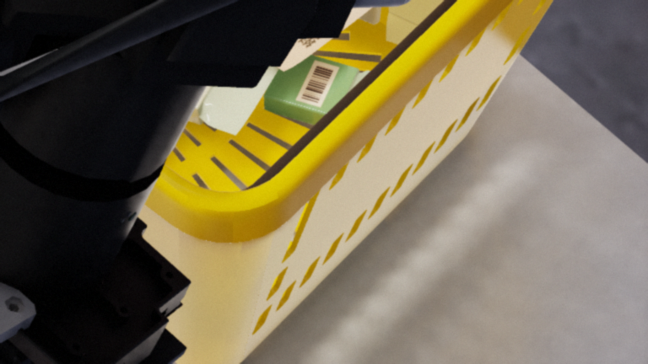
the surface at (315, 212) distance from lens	99.8 centimetres.
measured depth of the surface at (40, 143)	71.0 centimetres.
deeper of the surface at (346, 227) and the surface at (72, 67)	The surface at (346, 227).
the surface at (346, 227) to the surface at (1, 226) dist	37.2 centimetres.
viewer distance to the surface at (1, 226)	73.5 centimetres.
